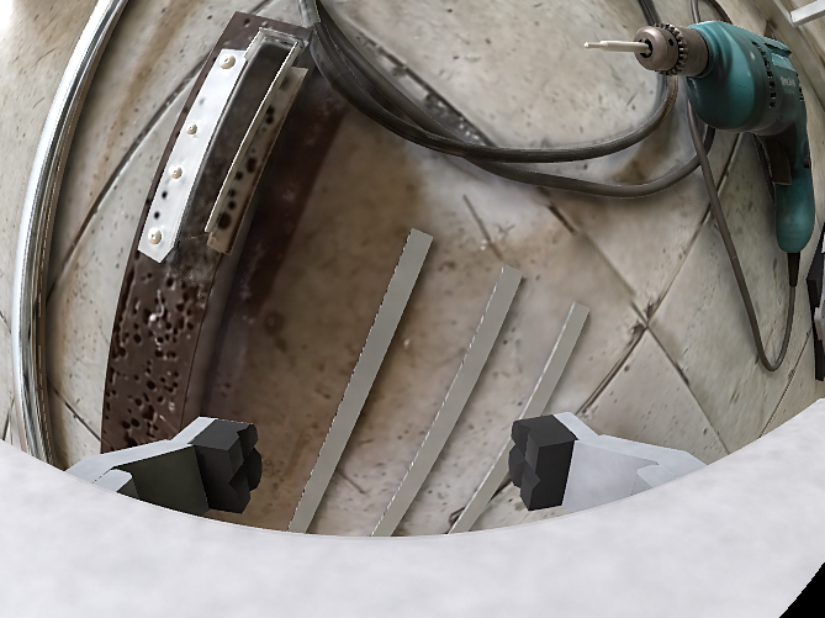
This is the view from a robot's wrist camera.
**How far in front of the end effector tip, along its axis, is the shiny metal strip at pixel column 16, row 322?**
Approximately 70 mm.

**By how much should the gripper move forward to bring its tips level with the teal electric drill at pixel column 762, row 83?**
Still 41 mm.

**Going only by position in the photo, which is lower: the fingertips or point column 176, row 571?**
In the photo, point column 176, row 571 appears lower than the fingertips.

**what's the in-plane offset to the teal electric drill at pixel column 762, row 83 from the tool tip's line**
Slide 232 mm right and 154 mm up.

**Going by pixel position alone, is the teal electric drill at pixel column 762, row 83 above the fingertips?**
Yes.

